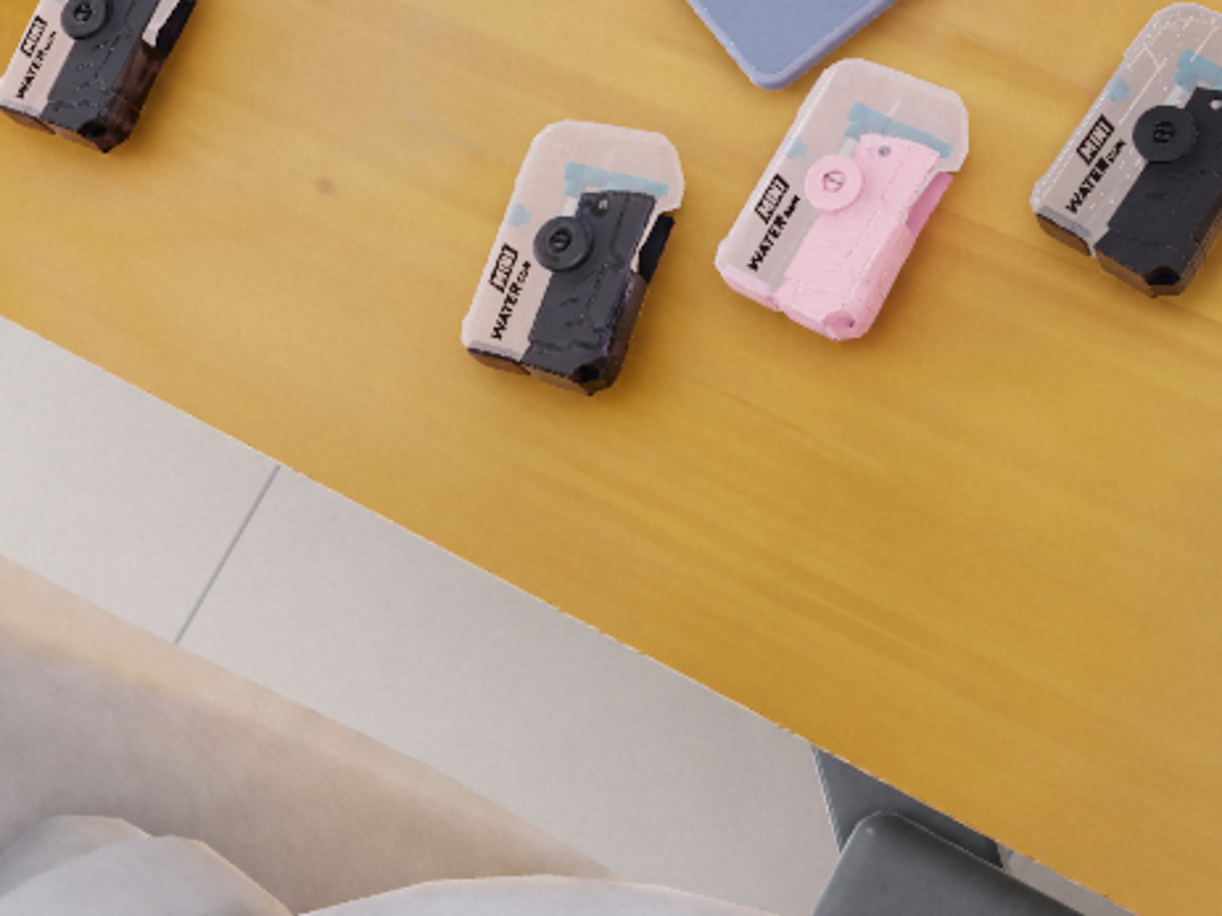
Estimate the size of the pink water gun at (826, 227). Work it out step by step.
True size ≈ 9.4 cm
Opposite edges: (780, 310), (912, 76)
Size in the image = √((912 - 780)² + (310 - 76)²) = 269 px
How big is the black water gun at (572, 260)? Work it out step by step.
True size ≈ 9.5 cm
Opposite edges: (531, 374), (621, 127)
Size in the image = √((621 - 531)² + (374 - 127)²) = 263 px
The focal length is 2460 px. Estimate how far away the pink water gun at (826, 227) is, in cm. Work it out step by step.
Distance from the camera = focal length · true size / size in the image = 2460 · 9.4 / 269 = 86.0 cm
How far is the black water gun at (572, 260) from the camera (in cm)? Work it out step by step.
Distance from the camera = focal length · true size / size in the image = 2460 · 9.5 / 263 = 88.9 cm
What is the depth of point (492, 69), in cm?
93.3
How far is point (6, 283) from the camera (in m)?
0.962
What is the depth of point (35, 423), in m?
1.838
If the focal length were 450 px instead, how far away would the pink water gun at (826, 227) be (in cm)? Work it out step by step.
Distance from the camera = focal length · true size / size in the image = 450 · 9.4 / 269 = 15.7 cm
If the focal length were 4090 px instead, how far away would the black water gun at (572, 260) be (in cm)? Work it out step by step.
Distance from the camera = focal length · true size / size in the image = 4090 · 9.5 / 263 = 147.7 cm
